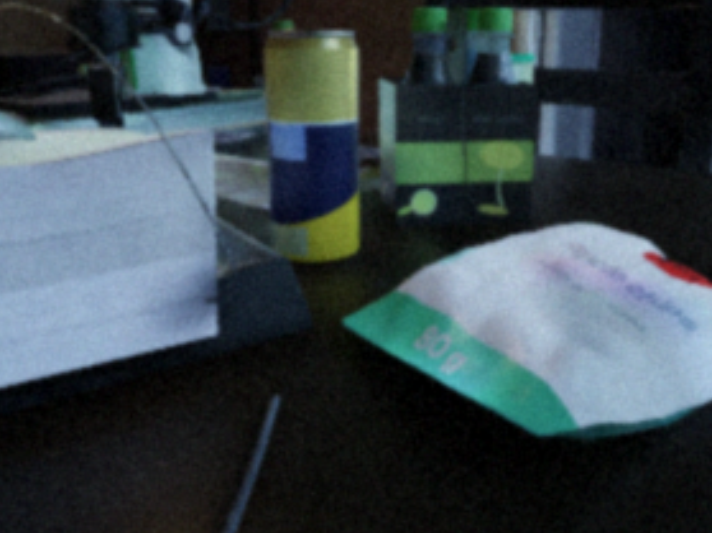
**What's the range from the camera to the black chair at x=669, y=90 (centimeters)?**
The depth is 71.9 cm.

**Compute the norm of the vector from the black chair at x=669, y=90 to the snack bag at x=639, y=363. In centimeters, please.**
Best guess: 60.0 cm.

**What's the camera's distance to the point at x=49, y=490 (centimeters)?**
The point at x=49, y=490 sits about 22.0 cm away.

**Do you think the point at x=31, y=368 or the point at x=409, y=75 is closer to the camera?**
I'd say the point at x=31, y=368.

